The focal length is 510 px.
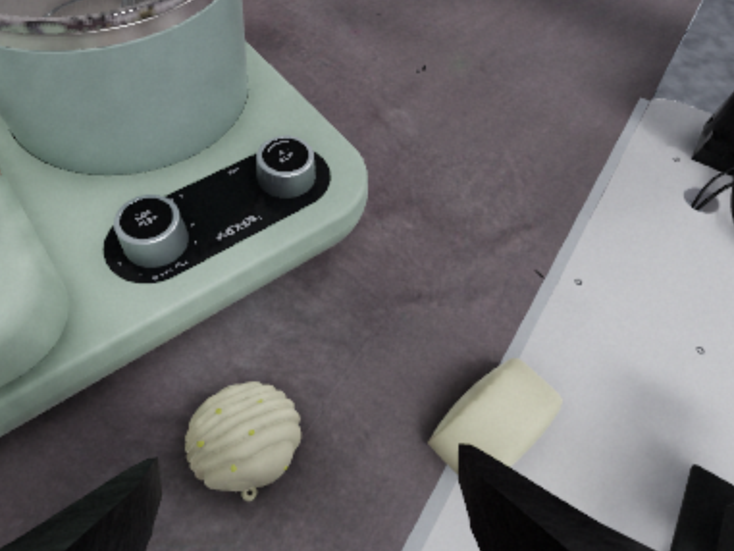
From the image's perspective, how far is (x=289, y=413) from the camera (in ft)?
0.84

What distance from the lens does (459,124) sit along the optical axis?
419 millimetres

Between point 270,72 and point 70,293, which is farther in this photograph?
point 270,72

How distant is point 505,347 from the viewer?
1.033ft

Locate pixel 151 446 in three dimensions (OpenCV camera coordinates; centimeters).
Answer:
(-11.5, 9.1, 26.0)

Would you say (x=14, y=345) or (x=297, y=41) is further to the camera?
(x=297, y=41)

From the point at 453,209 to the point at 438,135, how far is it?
7.5cm

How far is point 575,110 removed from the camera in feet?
1.45

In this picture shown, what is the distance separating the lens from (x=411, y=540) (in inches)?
9.89

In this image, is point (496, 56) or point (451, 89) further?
point (496, 56)

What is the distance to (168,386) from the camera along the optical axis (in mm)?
278

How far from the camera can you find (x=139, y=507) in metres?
0.10

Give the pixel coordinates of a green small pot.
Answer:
(195, 66)

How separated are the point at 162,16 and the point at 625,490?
33.0cm

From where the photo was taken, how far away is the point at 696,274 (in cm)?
36.1

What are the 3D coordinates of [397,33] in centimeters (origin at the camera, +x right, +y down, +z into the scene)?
(2.8, -22.5, 47.9)

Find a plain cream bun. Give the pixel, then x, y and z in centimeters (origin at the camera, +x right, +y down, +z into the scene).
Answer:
(507, 403), at (6.8, 6.3, 25.2)

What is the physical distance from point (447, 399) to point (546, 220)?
15.9 centimetres

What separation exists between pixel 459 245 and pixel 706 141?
0.22m
